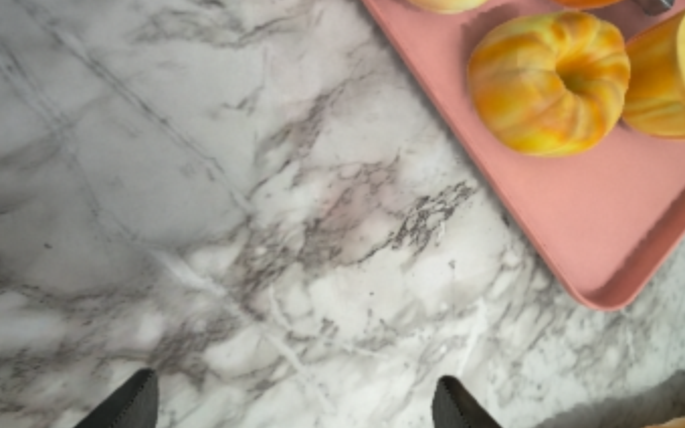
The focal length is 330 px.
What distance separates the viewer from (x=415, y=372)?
20.2 centimetres

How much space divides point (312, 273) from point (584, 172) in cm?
20.4

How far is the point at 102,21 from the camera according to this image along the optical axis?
15.1 centimetres

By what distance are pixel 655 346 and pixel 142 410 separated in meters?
0.322

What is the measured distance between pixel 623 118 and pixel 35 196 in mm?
365

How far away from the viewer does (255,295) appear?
174 millimetres

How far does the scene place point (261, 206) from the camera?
0.176 meters

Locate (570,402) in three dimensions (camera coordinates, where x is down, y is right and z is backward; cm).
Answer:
(11.6, 14.0, -23.7)

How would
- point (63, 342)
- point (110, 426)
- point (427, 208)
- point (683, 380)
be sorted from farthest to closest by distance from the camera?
point (683, 380), point (427, 208), point (63, 342), point (110, 426)

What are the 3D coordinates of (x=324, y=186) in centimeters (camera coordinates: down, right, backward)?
(-1.7, -1.3, -18.8)

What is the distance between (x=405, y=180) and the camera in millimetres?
204

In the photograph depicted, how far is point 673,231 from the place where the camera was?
10.10 inches

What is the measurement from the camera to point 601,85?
206 mm

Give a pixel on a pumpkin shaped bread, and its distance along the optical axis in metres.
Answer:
(540, 69), 0.188 metres

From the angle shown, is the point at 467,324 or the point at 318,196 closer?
the point at 318,196

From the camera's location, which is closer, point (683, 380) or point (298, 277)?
point (298, 277)

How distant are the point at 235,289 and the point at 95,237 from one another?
7.1cm

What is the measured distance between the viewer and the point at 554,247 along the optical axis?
234 mm
